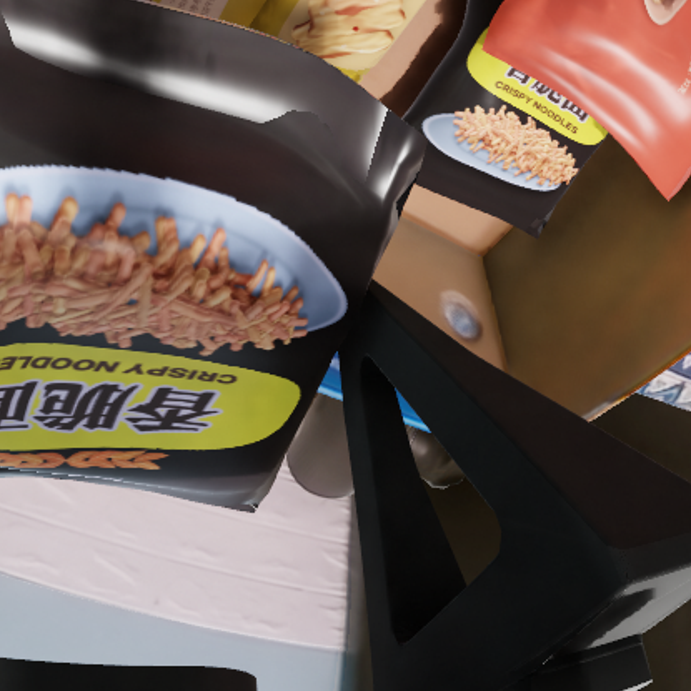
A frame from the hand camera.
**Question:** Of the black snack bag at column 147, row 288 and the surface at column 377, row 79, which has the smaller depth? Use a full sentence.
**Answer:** In the comparison between the black snack bag at column 147, row 288 and the surface at column 377, row 79, the closer to the camera is the black snack bag at column 147, row 288.

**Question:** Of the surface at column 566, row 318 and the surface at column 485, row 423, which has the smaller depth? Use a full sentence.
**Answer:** In the comparison between the surface at column 566, row 318 and the surface at column 485, row 423, the closer to the camera is the surface at column 485, row 423.

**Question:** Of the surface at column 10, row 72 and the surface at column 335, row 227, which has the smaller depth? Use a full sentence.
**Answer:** In the comparison between the surface at column 10, row 72 and the surface at column 335, row 227, the closer to the camera is the surface at column 10, row 72.

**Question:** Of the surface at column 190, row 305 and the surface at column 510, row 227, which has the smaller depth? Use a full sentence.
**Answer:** In the comparison between the surface at column 190, row 305 and the surface at column 510, row 227, the closer to the camera is the surface at column 190, row 305.

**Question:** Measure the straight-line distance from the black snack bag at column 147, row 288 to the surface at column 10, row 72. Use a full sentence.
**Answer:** A straight line from the black snack bag at column 147, row 288 to the surface at column 10, row 72 would be 3.5 centimetres long.

